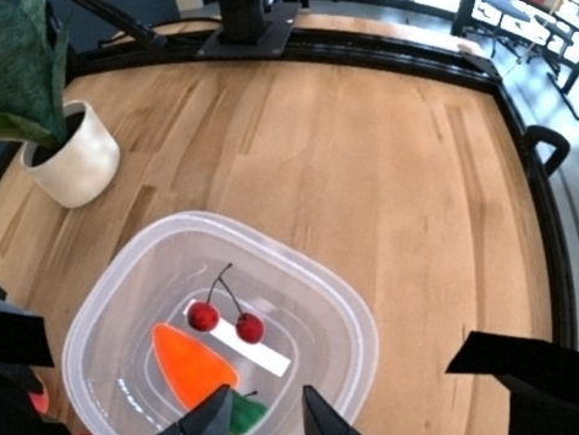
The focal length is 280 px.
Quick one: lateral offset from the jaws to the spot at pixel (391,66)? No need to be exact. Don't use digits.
Fifteen centimetres right.

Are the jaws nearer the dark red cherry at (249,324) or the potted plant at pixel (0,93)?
The dark red cherry.

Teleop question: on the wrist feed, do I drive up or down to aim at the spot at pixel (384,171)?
Up.

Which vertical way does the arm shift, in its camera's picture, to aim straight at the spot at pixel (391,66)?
Up.

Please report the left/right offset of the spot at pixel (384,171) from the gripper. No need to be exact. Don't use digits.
Ten centimetres right.

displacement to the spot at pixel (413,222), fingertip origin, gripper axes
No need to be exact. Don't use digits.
Twelve centimetres right / six centimetres up / twelve centimetres forward.

